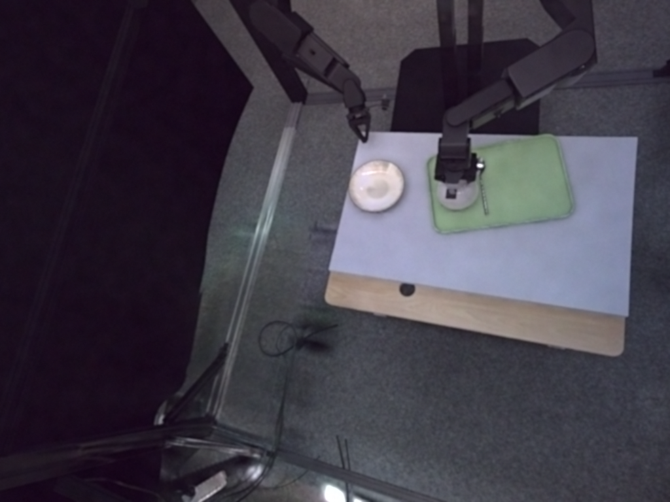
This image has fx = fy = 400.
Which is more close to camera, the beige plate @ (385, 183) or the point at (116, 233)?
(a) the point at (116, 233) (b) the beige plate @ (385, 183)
b
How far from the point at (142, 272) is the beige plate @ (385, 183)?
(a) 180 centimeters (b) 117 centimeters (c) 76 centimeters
b
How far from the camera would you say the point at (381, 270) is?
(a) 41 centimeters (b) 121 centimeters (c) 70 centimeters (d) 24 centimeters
b
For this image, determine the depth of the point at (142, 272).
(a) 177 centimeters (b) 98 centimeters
a
